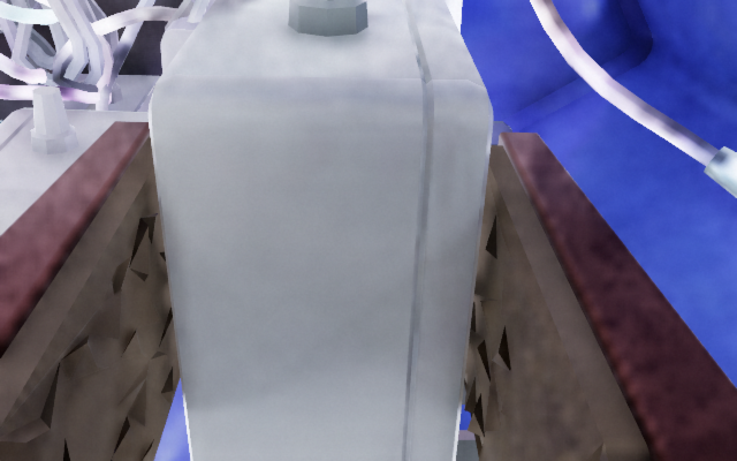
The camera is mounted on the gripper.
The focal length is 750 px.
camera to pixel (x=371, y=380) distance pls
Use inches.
around 2.5 inches
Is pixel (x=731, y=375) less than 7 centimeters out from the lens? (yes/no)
no
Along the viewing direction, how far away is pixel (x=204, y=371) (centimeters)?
around 6.4 centimeters
